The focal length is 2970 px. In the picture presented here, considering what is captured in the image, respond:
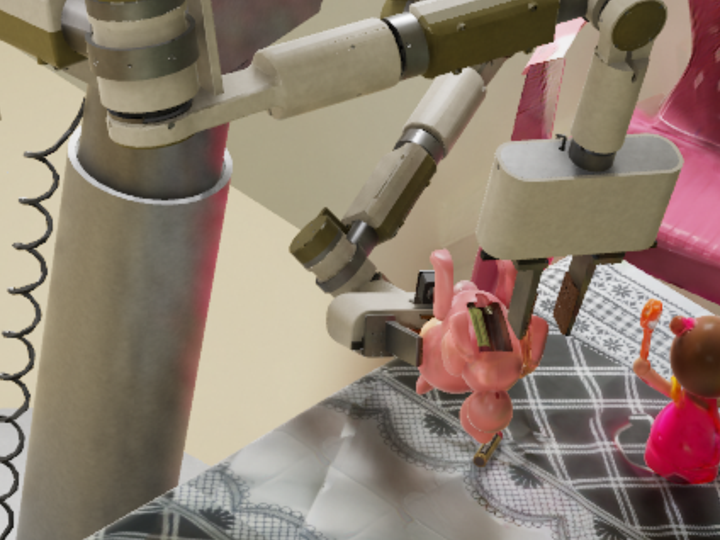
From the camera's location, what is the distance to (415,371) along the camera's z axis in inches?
114.04

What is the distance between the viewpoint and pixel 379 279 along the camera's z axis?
287.8 centimetres

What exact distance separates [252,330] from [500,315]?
1.671 m

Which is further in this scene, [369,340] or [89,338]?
[89,338]

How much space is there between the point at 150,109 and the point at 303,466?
30.12 inches

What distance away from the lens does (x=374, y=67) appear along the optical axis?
2124mm

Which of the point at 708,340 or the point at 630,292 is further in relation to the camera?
the point at 630,292

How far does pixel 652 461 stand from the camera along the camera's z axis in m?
2.827

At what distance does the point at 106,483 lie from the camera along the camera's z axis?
293.8cm

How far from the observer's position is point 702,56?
11.404ft

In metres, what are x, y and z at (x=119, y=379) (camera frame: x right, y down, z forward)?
(-0.232, 0.106, 2.863)

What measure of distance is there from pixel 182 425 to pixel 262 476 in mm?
244

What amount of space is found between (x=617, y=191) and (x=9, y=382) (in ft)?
6.092

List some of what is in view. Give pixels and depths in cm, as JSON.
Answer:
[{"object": "pink dress doll toy", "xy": [686, 435], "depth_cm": 279.8}, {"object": "pink animal toy", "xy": [486, 377], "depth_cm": 249.4}]

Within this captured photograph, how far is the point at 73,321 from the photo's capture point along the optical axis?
284.6 cm

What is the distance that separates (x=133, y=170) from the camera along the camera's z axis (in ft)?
8.984

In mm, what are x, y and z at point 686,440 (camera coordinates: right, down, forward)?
(308, 161, 2798)

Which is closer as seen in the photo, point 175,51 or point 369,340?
point 175,51
